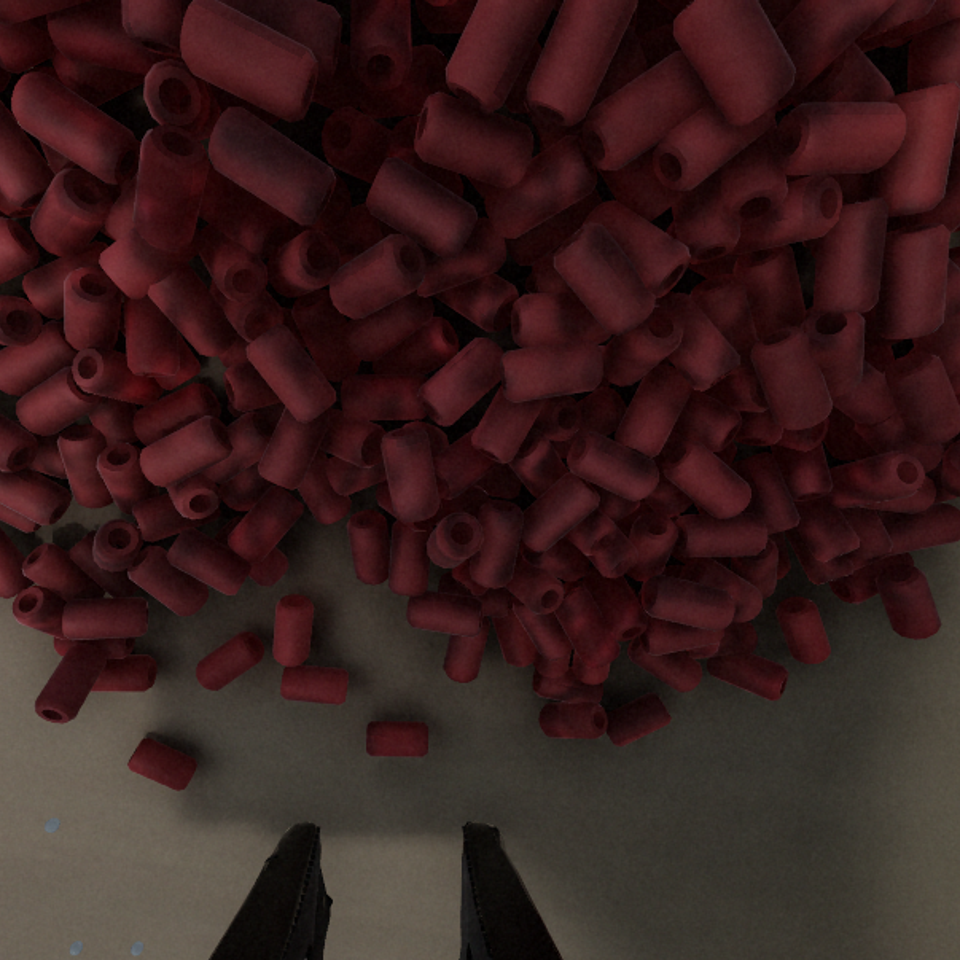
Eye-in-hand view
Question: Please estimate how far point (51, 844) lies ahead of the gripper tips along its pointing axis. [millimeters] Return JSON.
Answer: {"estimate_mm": 19}

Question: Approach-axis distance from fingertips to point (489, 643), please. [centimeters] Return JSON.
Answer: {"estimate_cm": 1.9}

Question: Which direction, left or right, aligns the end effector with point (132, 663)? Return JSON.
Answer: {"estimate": "left"}

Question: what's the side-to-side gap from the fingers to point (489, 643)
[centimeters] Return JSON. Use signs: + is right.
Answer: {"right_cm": 1.6}

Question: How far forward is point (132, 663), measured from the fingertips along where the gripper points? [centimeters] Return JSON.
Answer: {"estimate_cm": 1.5}

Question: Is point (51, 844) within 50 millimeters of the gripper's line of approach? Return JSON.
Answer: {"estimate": false}

